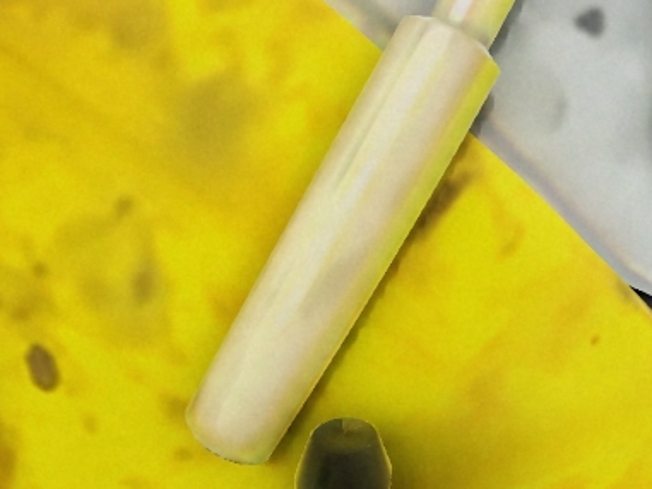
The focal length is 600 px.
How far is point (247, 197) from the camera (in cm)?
9.8
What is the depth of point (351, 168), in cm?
8.6
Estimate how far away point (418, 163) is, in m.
0.085
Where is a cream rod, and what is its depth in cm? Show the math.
Location: (245, 416)
Edges: (345, 121), (442, 176)
Span in the image = sqrt((442 - 345)^2 + (176 - 121)^2) = 112 px
Actual span ≈ 1.7 cm
Distance = focal length * actual span / span in the image = 600 * 1.7 / 112 = 9.1 cm
